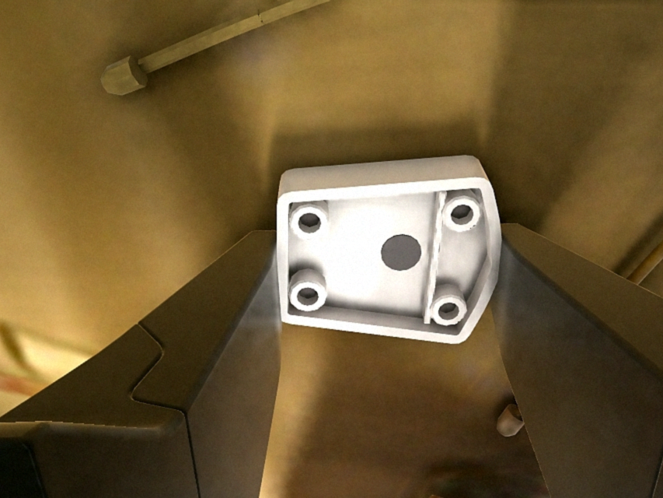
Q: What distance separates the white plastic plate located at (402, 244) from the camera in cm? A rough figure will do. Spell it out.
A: ten centimetres
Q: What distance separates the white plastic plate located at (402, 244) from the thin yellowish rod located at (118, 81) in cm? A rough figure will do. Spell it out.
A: four centimetres
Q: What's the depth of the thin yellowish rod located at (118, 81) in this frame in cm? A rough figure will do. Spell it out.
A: nine centimetres
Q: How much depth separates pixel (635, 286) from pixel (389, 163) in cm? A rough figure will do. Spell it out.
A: two centimetres
